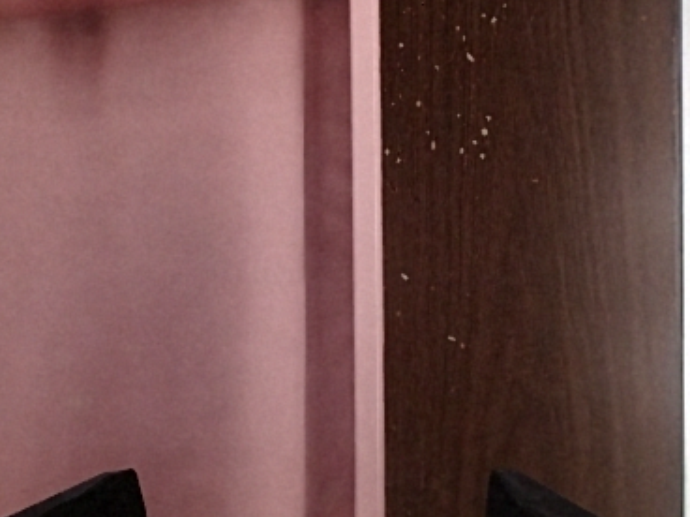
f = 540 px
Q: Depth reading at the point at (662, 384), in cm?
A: 30.0
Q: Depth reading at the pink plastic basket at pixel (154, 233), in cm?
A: 21.5
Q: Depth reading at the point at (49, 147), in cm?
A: 22.7
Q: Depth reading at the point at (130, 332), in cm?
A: 21.2
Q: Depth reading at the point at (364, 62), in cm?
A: 12.3
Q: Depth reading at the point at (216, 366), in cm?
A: 20.4
